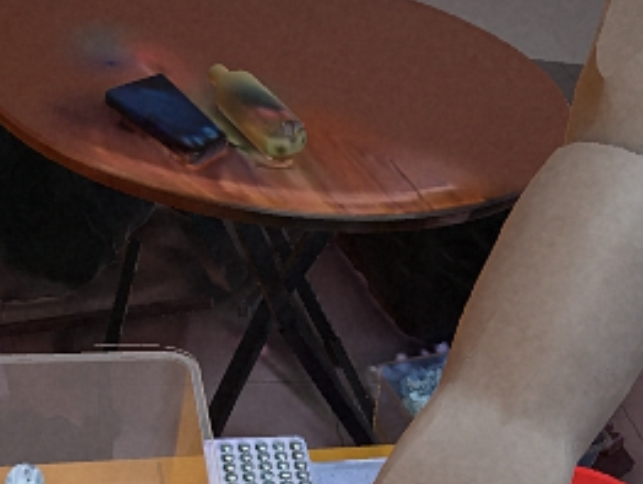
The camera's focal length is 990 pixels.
**I'm trying to figure out if the surface at (276, 291) or the dark blue case at (153, 114) is closer to the camera. Which?**
dark blue case at (153, 114)

**Depth-wise, which is further back, the bottle at (271, 116) or the surface at (573, 310)?**
bottle at (271, 116)

**How far back from the lens is the surface at (622, 394)? (Unit: m) No need to be exact. Digits only.**
0.5

**Please tell me the depth of the surface at (123, 42) as seen from the camera. (Unit: m) No need to be exact. Digits only.**
1.2

